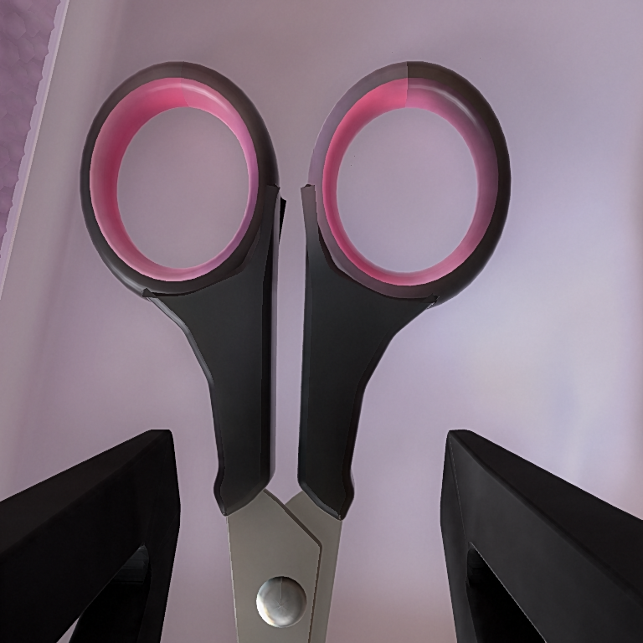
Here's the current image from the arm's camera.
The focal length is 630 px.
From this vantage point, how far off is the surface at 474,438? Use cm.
7.3 cm
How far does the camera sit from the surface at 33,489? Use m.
0.054 m
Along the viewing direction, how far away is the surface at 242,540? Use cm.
8.8 cm
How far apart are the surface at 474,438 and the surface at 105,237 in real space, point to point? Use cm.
5.6 cm
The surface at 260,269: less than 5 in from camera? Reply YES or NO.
YES
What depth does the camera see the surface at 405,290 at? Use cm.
8.5 cm
